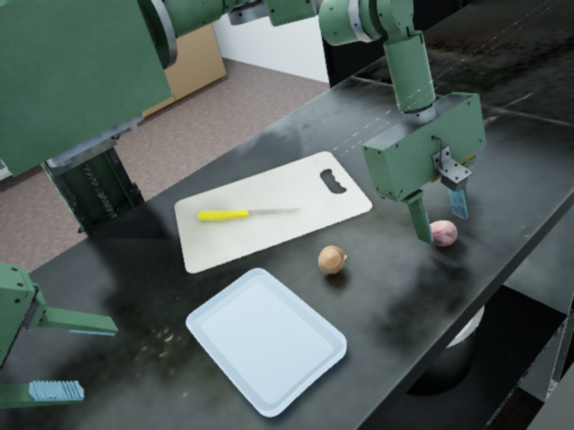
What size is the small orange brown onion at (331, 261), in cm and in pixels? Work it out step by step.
Real size ≈ 3.9 cm
Endpoints: (331, 245), (331, 273)
Size in the image = 273 - 245 = 28 px
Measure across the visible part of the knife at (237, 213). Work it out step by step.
Real size ≈ 17.0 cm
Endpoints: (197, 216), (294, 211)
Size in the image = √((294 - 197)² + (216 - 211)²) = 97 px
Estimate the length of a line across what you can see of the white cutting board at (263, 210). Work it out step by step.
Real size ≈ 30.9 cm
Endpoints: (180, 239), (353, 180)
Size in the image = √((353 - 180)² + (239 - 180)²) = 183 px
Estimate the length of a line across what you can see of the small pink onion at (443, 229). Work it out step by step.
Real size ≈ 3.5 cm
Endpoints: (441, 220), (447, 245)
Size in the image = √((447 - 441)² + (245 - 220)²) = 26 px
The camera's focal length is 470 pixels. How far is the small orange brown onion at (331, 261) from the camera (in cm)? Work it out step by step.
Distance = focal length · real size / size in the image = 470 · 3.9 / 28 = 65.5 cm
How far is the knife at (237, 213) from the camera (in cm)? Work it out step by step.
Distance = focal length · real size / size in the image = 470 · 17.0 / 97 = 82.4 cm
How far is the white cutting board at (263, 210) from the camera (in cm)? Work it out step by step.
Distance = focal length · real size / size in the image = 470 · 30.9 / 183 = 79.4 cm
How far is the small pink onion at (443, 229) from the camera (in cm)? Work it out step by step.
Distance = focal length · real size / size in the image = 470 · 3.5 / 26 = 63.3 cm
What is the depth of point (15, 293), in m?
0.369
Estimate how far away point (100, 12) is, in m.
0.653
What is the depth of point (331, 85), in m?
1.963
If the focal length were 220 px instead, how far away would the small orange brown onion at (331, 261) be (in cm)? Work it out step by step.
Distance = focal length · real size / size in the image = 220 · 3.9 / 28 = 30.6 cm
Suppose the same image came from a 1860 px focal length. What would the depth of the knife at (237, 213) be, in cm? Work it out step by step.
Distance = focal length · real size / size in the image = 1860 · 17.0 / 97 = 326.0 cm
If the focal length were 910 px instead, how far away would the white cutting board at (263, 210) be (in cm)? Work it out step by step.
Distance = focal length · real size / size in the image = 910 · 30.9 / 183 = 153.7 cm
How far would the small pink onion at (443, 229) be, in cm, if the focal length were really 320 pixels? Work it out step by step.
Distance = focal length · real size / size in the image = 320 · 3.5 / 26 = 43.1 cm
